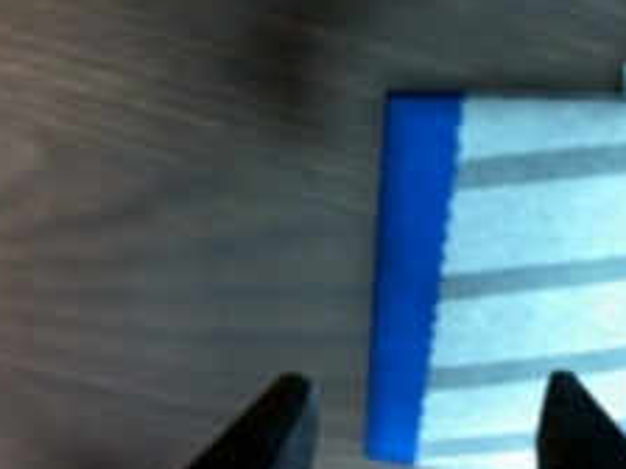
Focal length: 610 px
How far back from the lens is the spot at [605, 302]?
[A] 124 millimeters
[B] 263 millimeters
[C] 556 millimeters
[A]
What distance is the spot at [442, 26] from the camera at?
[A] 201 millimeters
[B] 107 millimeters
[B]
What is the distance between the camera and the spot at [289, 85]?
[A] 118 millimeters
[B] 84 millimeters
[A]
What's the distance from my viewpoint to the spot at [230, 235]?
[A] 302 millimeters
[B] 137 millimeters
[B]
Find the distance between the spot at [591, 48] and the camera.
[A] 28 millimeters
[B] 104 millimeters
[C] 43 millimeters
[D] 67 millimeters
[B]
What's the depth of the spot at [470, 422] in this frame?
[A] 363 millimeters
[B] 147 millimeters
[C] 94 millimeters
[D] 231 millimeters
[B]
Could you tell me how far apart the spot at [470, 422] and the spot at [591, 48] really are?
[A] 162 millimeters
[B] 96 millimeters
[B]
